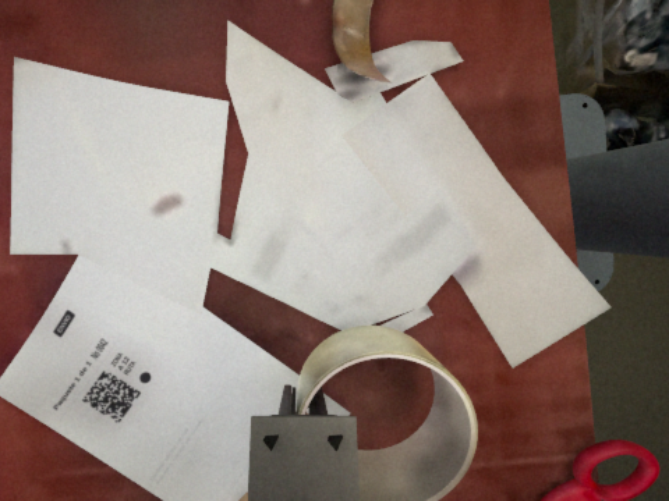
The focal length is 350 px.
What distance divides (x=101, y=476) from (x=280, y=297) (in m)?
0.184

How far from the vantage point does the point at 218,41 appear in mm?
215

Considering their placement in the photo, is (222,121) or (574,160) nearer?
(222,121)

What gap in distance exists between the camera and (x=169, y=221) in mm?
220

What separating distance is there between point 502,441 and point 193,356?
223 mm

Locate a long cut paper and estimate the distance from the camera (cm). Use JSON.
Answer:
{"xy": [502, 274], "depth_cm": 24.3}

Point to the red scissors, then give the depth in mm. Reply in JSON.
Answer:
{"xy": [651, 471], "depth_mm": 257}

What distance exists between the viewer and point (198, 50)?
0.214 metres

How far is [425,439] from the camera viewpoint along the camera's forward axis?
0.707ft

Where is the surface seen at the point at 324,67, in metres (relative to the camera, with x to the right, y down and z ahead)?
(-0.008, -0.116, 0.223)

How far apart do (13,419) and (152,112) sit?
0.234 metres

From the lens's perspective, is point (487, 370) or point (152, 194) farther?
point (487, 370)

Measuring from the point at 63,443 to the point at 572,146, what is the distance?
1088 millimetres

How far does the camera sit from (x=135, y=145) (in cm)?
21.3

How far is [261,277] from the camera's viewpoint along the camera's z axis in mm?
229

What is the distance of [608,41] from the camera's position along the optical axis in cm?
110.4

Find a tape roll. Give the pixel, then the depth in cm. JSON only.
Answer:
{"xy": [432, 468], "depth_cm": 19.4}

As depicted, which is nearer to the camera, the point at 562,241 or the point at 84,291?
the point at 84,291

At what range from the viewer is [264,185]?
224 millimetres

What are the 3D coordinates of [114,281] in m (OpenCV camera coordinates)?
(-0.147, 0.021, 0.220)
